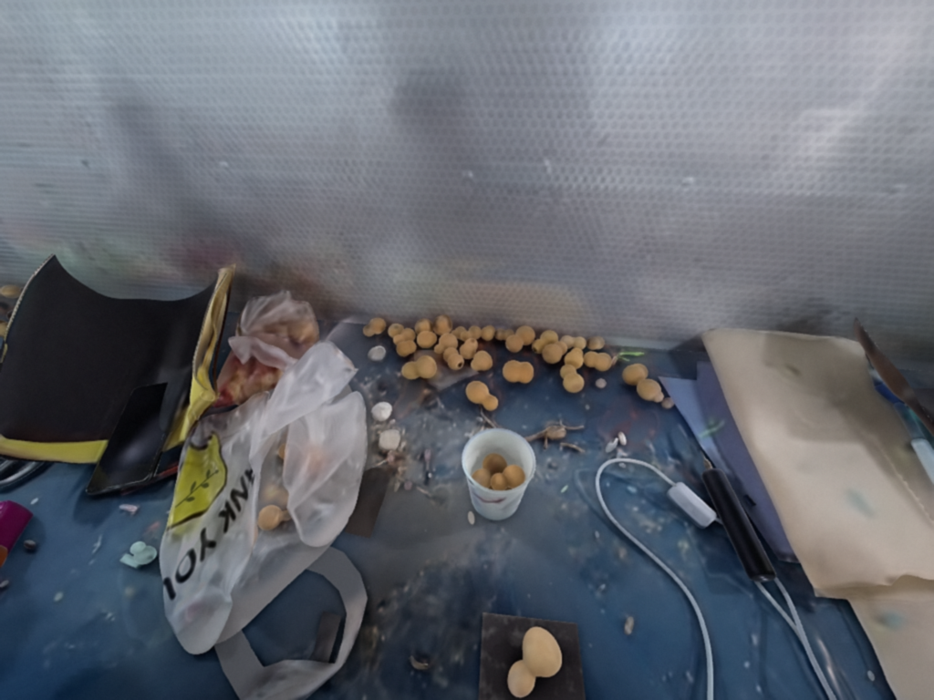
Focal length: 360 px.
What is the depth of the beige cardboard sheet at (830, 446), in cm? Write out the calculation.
Real span ≈ 34.0 cm
Edge pixels: (779, 331), (892, 584)
Apparent span = √((892 - 779)² + (584 - 331)²) = 277 px
Distance = focal length × real span / apparent span = 360 × 34.0 / 277 = 44.2 cm
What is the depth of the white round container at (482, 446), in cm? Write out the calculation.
Real span ≈ 9.1 cm
Edge pixels: (490, 428), (512, 513)
Apparent span = √((512 - 490)² + (513 - 428)²) = 88 px
Distance = focal length × real span / apparent span = 360 × 9.1 / 88 = 37.2 cm
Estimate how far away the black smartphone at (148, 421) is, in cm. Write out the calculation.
Real span ≈ 14.4 cm
Edge pixels: (116, 490), (167, 382)
Apparent span = √((167 - 116)² + (490 - 382)²) = 119 px
Distance = focal length × real span / apparent span = 360 × 14.4 / 119 = 43.6 cm
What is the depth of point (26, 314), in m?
0.44
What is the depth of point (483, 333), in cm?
59.0
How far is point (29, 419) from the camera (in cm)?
42.9
